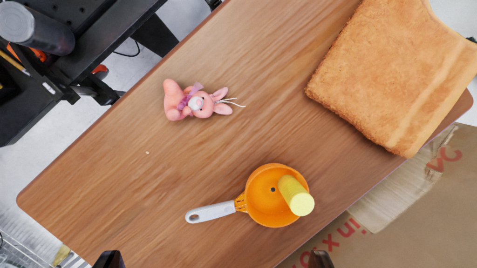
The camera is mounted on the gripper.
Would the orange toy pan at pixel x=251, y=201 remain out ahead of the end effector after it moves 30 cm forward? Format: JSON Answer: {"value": false}
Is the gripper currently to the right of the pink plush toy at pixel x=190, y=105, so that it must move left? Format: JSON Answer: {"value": true}
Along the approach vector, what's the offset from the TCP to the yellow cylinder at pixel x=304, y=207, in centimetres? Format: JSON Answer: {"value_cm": 10.9}
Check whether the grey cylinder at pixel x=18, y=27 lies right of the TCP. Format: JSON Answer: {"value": false}
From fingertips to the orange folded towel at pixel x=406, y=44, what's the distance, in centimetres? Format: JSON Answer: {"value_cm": 32.1}
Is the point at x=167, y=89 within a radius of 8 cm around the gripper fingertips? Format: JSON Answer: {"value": false}
